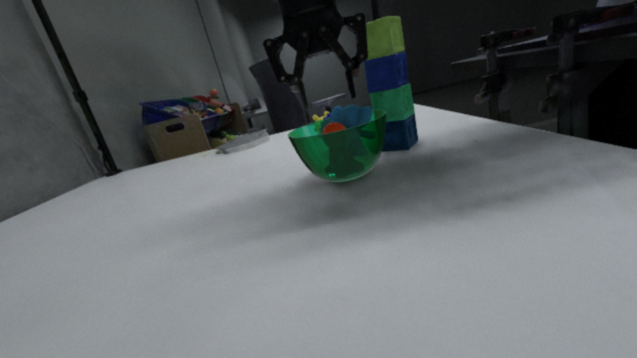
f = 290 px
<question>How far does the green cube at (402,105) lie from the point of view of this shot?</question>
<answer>Roughly 48.0 cm</answer>
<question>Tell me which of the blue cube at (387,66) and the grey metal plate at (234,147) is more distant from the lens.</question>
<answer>The grey metal plate</answer>
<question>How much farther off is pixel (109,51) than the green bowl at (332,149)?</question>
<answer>Roughly 117.3 cm</answer>
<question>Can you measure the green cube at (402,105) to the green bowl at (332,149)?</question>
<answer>Roughly 17.9 cm</answer>
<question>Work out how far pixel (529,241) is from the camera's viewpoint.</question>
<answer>Roughly 21.9 cm</answer>
